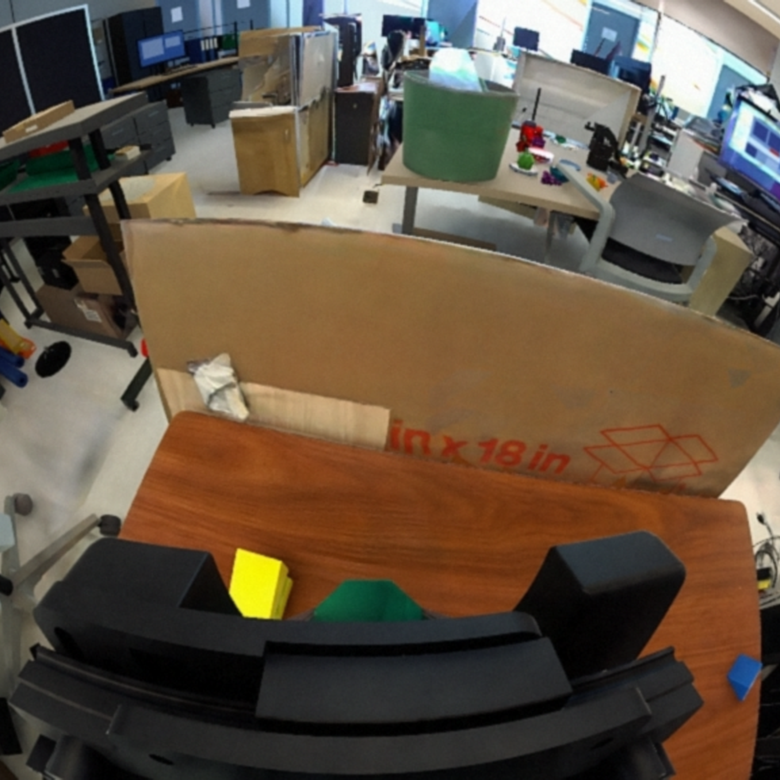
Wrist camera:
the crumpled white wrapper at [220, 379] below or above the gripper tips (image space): Above.
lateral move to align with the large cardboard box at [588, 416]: Right 7.0in.
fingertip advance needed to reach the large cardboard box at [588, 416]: 5.8in.
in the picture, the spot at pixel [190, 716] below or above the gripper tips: Below.
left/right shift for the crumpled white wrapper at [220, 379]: Left 4.7in.
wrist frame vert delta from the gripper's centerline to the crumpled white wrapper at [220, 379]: Up 1.6in.
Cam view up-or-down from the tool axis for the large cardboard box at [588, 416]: Up.
